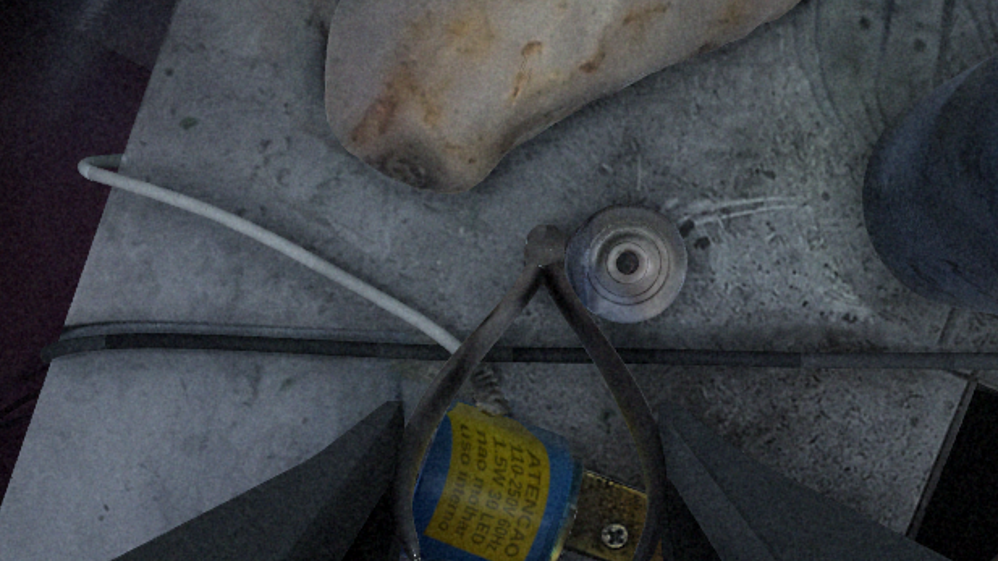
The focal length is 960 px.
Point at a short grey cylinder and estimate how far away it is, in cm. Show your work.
Pixel: (615, 299)
Edges: (600, 209), (653, 316)
Apparent size = sqrt((653 - 600)^2 + (316 - 209)^2) = 119 px
True size: about 3.0 cm
Distance = focal length * true size / apparent size = 960 * 3.0 / 119 = 24.2 cm
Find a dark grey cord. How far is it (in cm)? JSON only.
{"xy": [890, 362], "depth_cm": 23.5}
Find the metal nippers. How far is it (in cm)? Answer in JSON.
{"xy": [536, 249], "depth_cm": 21.4}
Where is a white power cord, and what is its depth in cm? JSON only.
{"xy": [445, 338], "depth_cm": 23.9}
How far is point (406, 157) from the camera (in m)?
0.218
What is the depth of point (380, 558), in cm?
15.0
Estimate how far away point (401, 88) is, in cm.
21.4
